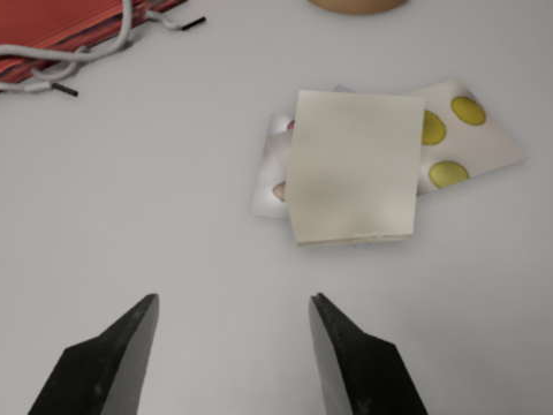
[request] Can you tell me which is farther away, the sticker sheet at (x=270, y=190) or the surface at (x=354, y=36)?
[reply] surface at (x=354, y=36)
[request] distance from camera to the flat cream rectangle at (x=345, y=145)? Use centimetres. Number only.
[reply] 28.7
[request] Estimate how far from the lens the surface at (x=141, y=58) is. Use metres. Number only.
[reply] 0.351
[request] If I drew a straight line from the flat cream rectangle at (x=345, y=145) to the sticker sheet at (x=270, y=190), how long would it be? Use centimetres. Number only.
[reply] 5.1
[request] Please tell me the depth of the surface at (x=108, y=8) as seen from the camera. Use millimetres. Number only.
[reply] 359
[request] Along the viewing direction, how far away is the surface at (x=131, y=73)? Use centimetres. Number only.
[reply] 34.2
